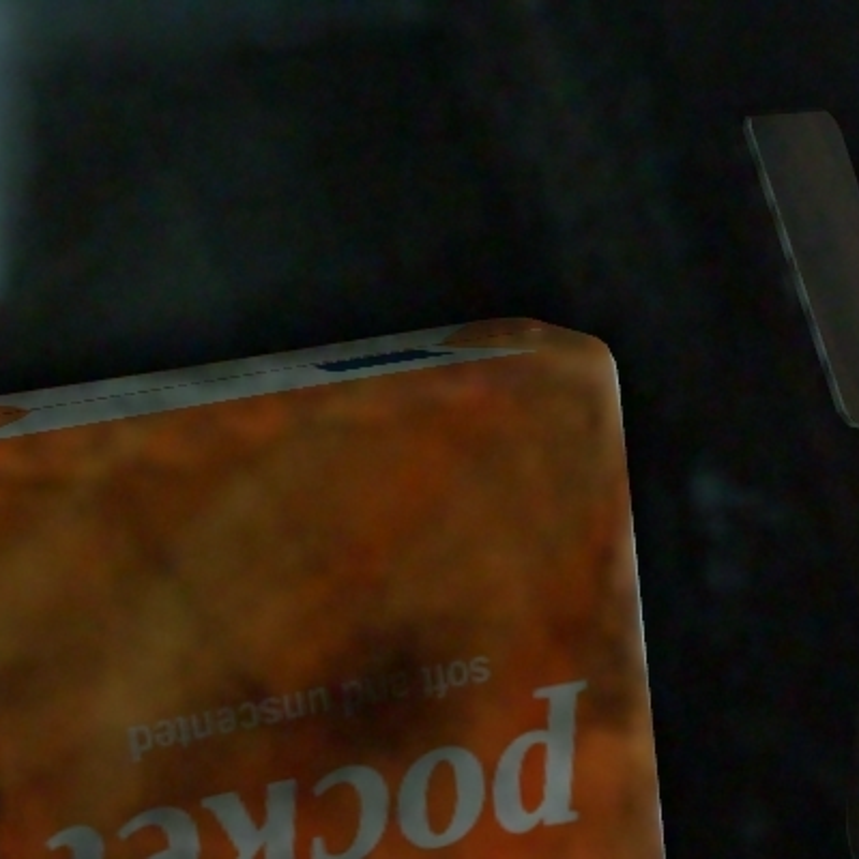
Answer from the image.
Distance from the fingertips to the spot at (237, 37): 5.7 cm.
